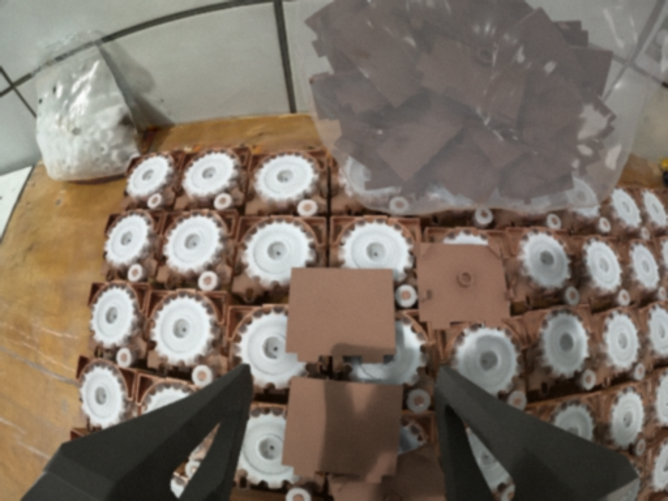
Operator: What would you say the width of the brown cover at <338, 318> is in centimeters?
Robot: 5.7 cm
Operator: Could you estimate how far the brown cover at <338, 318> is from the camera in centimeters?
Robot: 16.1 cm
